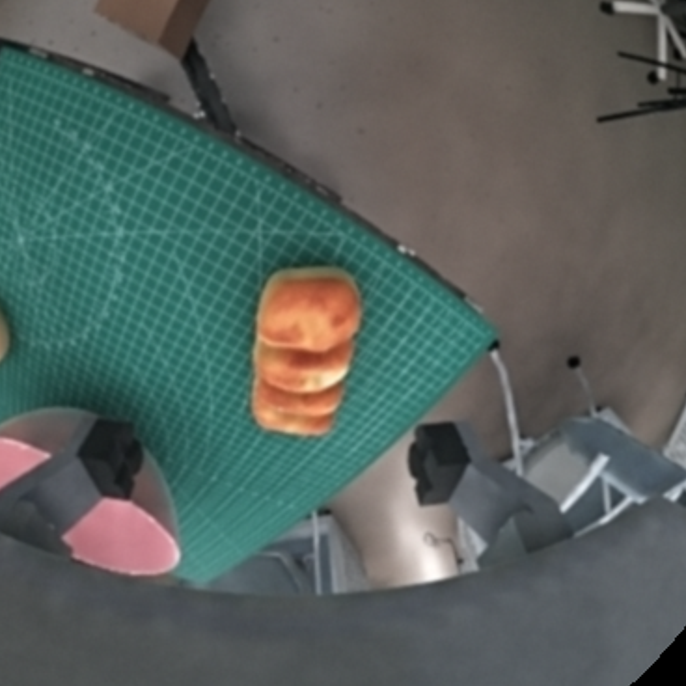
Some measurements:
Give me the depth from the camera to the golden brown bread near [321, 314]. The camera is 184 millimeters from the golden brown bread near [321, 314].
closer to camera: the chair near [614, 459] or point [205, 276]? It's point [205, 276].
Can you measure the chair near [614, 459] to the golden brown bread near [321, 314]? Roughly 998 millimeters.
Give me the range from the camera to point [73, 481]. 62 millimeters or so.
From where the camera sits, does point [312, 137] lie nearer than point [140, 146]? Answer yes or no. No.
